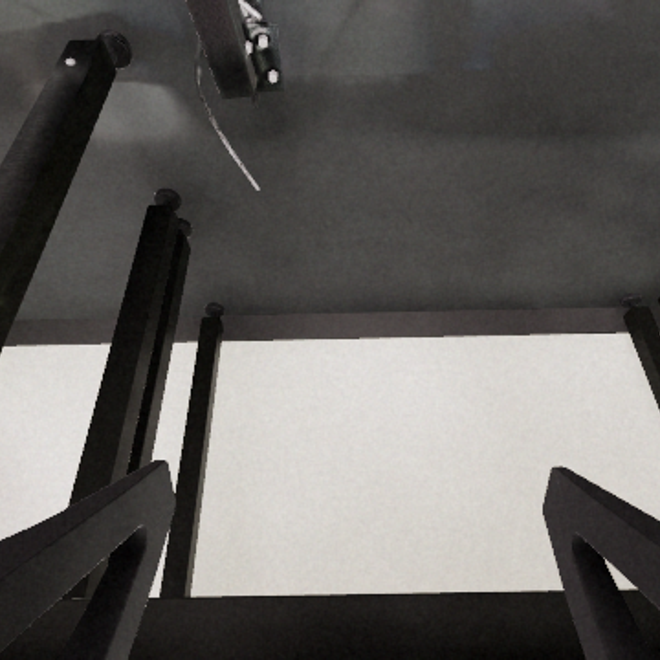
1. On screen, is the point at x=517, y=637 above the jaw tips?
no
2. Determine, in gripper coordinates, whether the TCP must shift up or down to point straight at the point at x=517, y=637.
down
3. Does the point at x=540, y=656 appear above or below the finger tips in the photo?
below
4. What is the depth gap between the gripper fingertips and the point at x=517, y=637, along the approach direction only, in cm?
10cm
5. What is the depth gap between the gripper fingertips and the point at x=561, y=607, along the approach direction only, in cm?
11cm
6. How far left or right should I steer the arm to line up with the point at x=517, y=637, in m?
right by 0.10m
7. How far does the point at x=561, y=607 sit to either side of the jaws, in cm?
right by 13cm
